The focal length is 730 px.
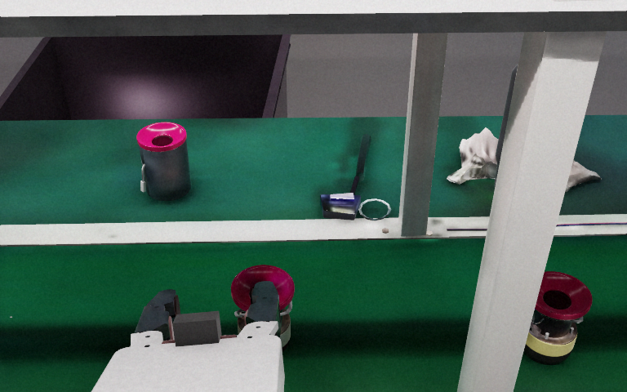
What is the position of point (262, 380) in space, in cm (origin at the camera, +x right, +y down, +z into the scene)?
(-4.1, 14.9, 58.7)

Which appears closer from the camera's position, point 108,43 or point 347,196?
point 347,196

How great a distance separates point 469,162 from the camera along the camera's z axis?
122.1 centimetres

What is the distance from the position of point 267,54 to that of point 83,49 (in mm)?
511

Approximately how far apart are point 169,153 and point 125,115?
1096 millimetres

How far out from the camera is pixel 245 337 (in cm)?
67.6

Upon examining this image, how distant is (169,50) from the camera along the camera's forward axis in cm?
202.6

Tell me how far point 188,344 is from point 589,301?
480mm

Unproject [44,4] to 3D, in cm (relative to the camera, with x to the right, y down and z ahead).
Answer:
(-15.7, -11.2, 42.4)

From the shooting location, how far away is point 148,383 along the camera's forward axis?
23.62 inches

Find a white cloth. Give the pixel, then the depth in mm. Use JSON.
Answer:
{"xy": [473, 157], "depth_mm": 1218}

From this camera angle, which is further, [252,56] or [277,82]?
[252,56]

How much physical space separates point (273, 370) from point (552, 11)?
0.356m

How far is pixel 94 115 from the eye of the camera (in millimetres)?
2148

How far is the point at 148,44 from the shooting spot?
2.016 m

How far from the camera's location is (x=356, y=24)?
0.423m

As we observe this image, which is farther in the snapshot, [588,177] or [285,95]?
[285,95]

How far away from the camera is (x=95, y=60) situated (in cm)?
204.4
